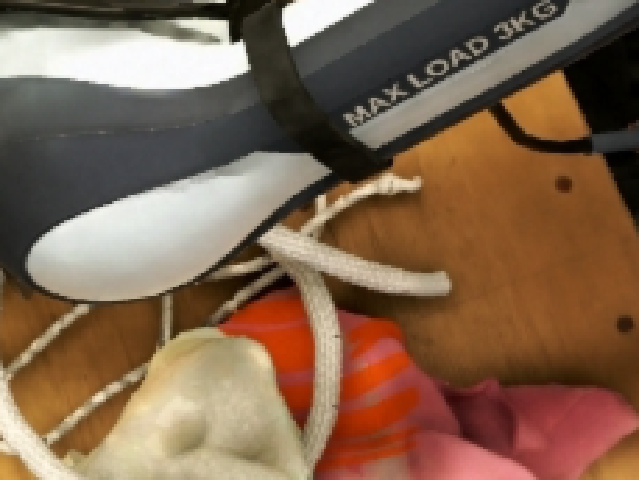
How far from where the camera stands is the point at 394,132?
0.55m

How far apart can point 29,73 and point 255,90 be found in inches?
2.77

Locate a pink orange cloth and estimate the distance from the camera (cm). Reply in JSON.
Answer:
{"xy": [425, 436], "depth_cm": 87.5}

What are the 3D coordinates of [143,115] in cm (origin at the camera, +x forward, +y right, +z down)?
(53.6, -5.0, -3.5)

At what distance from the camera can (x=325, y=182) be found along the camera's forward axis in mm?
564

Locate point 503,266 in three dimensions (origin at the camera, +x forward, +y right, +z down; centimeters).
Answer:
(95.9, 9.3, 1.4)

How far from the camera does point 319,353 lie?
896 millimetres

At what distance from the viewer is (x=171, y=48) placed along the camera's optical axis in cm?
54.6

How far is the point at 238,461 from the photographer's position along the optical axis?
0.85 metres

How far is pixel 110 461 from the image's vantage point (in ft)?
2.86

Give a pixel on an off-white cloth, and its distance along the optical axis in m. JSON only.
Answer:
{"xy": [219, 414], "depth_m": 0.870}

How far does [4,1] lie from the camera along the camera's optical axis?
1.782 ft

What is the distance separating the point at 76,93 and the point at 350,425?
1.273 feet

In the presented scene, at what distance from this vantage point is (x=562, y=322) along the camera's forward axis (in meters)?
0.95
